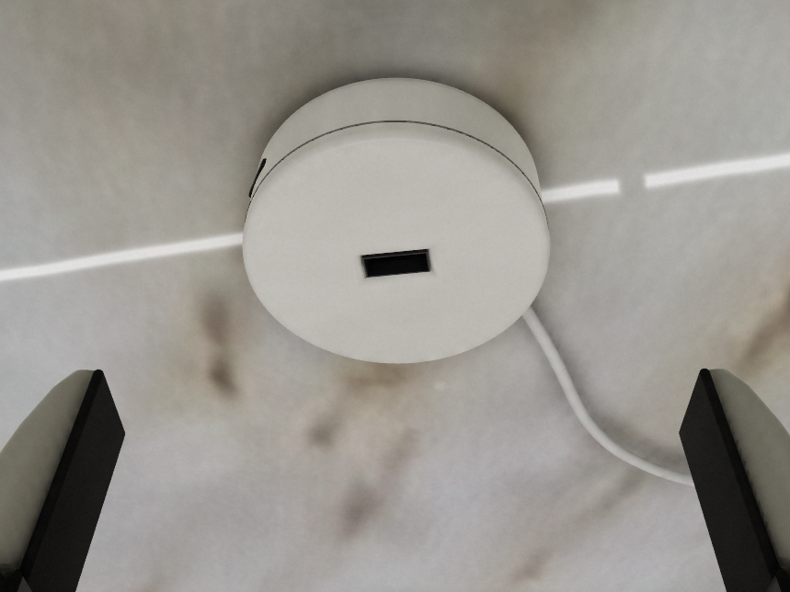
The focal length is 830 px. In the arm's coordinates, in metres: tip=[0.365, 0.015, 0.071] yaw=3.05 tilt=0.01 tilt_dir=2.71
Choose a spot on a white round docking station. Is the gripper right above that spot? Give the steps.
White round docking station: pixel (347, 214)
Where the gripper would land: (402, 251)
Gap right in the picture: about -0.010 m
Gap up in the picture: about 0.010 m
Picture right, in the arm's axes = (cos(yaw), sin(yaw)) = (cos(3.05), sin(3.05)) = (-0.996, 0.091)
Picture up, in the arm's axes = (-sin(yaw), cos(yaw)) = (-0.091, -0.996)
Move = gap right * picture right + gap up * picture up = -0.010 * (-0.996, 0.091) + 0.010 * (-0.091, -0.996) = (0.009, -0.011) m
Goal = tip + move = (0.365, 0.015) + (0.009, -0.011) = (0.374, 0.004) m
Length of the move = sqrt(0.009^2 + (-0.011)^2) = 0.014 m
Lined up (within 0.02 m)? 0.014 < 0.02, so yes
